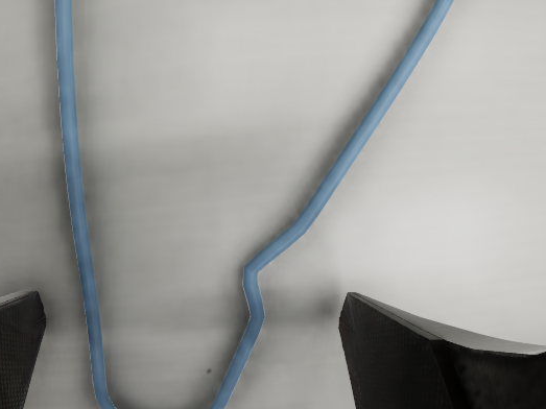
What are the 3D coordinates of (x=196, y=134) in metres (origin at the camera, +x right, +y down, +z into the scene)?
(-0.019, -0.018, 0.131)

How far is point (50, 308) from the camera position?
0.138 meters

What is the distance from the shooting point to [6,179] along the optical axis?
4.94 inches

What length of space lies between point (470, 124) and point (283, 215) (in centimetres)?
6.1

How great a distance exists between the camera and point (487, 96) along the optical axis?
14.1cm

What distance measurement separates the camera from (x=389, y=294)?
0.506 feet

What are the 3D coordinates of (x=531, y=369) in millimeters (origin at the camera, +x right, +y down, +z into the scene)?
(36, 22, 62)

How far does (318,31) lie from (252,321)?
0.081 m

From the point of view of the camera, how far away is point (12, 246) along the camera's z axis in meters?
0.131

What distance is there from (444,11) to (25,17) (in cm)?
10.7

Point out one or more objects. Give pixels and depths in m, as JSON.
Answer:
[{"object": "empty blue hanger", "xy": [337, 167], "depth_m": 0.132}]

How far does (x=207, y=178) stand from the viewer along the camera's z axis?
0.442 feet

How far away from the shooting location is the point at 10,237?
13.0 cm

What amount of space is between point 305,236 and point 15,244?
0.082 meters

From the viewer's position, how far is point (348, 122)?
13.6 centimetres
